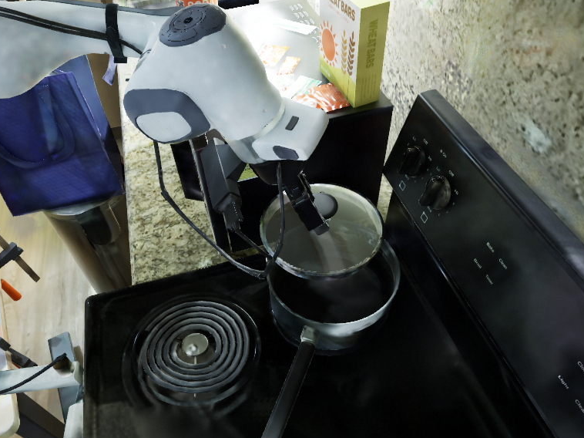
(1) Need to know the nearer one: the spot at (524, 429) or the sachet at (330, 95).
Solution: The spot at (524, 429).
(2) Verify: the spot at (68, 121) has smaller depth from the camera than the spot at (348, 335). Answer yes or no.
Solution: No.
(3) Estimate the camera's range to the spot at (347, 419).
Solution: 626 mm.
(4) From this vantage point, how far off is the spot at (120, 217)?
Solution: 1413 mm.
